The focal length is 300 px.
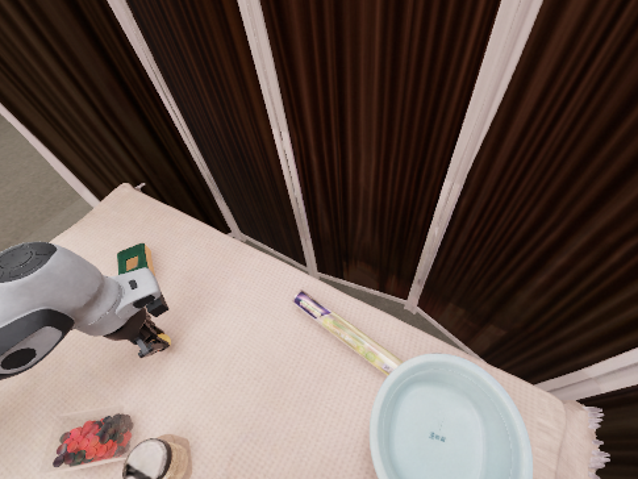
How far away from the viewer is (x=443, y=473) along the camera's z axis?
50.4 cm

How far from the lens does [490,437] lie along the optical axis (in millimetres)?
510

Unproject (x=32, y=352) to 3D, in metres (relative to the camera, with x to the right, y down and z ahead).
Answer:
(-0.362, 0.150, 0.446)

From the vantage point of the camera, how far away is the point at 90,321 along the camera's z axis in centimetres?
51.0

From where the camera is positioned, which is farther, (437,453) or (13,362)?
(437,453)

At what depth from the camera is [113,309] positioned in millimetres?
529

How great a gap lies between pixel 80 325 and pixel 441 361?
595 mm

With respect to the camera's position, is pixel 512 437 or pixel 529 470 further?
pixel 512 437

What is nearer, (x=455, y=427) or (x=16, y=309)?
(x=16, y=309)

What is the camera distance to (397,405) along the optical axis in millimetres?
574

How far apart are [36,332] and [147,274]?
16.8cm

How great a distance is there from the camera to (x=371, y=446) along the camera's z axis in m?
0.472

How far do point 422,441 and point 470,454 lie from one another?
8.5 cm

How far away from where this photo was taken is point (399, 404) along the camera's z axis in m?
0.576

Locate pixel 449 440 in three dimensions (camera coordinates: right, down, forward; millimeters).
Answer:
(255, 375, 528)

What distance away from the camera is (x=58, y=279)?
17.52 inches

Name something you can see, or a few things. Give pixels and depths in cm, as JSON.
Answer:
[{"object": "long cling wrap roll", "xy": [337, 325], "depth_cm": 65.3}, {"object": "clear box", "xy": [126, 445], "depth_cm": 60.1}, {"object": "glass jar", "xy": [182, 461], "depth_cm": 55.0}, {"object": "light blue basin", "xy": [441, 474], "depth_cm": 50.3}]

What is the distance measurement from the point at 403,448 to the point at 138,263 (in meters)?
0.745
